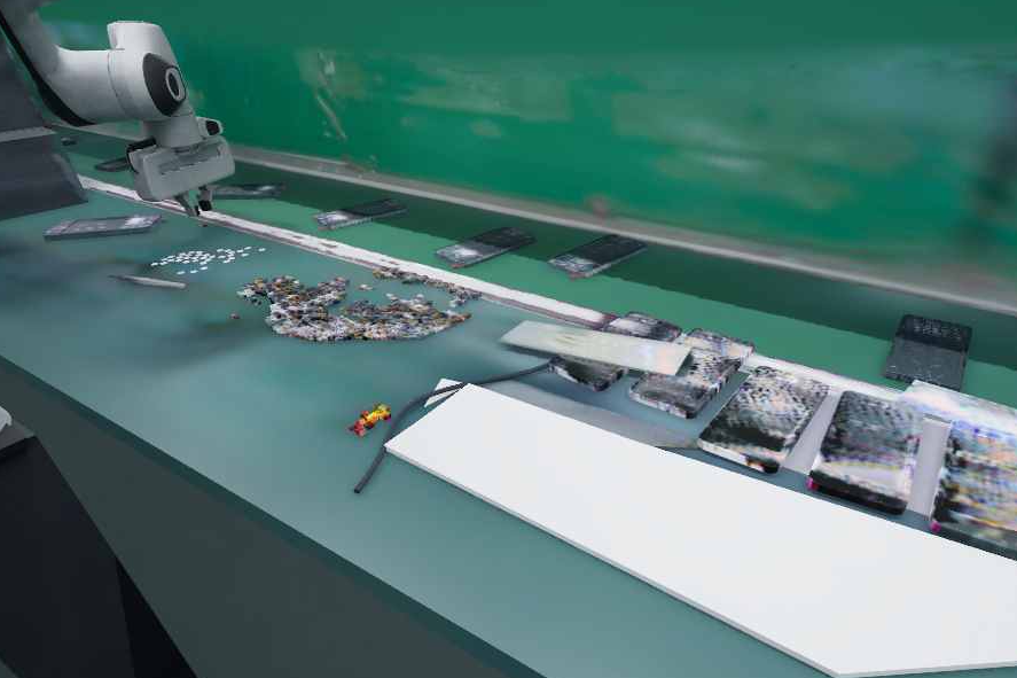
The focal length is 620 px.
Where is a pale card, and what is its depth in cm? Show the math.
Position in the image: (639, 356)
Opposite edges: (508, 332), (683, 361)
Size in the image = √((683 − 508)² + (361 − 332)²) = 177 px
Actual size ≈ 22.3 cm
Depth = focal length × actual size ÷ size in the image = 620 × 22.3 ÷ 177 = 78.1 cm
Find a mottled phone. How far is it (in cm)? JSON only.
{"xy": [720, 365], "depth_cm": 71.9}
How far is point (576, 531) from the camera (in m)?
0.514
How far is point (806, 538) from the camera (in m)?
0.504
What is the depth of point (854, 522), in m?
0.517
